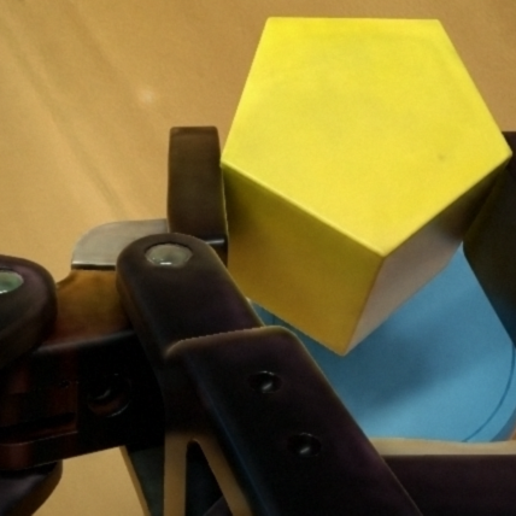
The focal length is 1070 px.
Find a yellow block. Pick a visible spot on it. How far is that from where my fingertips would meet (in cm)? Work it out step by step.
Where the fingertips would meet: pixel (341, 183), depth ~ 16.8 cm
Yellow block: pixel (363, 198), depth ~ 14.2 cm
Forward = object depth - fingertip depth = 14.2 - 16.8 = -2.6 cm
Right of the fingertips ~ -0.1 cm
Down from the fingertips ~ 0.2 cm
Distance = sqrt(forward**2 + right**2 + down**2) = sqrt((-2.6)**2 + (-0.1)**2 + 0.2**2) = 2.6 cm
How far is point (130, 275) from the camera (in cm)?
11.6
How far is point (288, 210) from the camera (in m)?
0.144
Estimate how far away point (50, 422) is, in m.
0.119
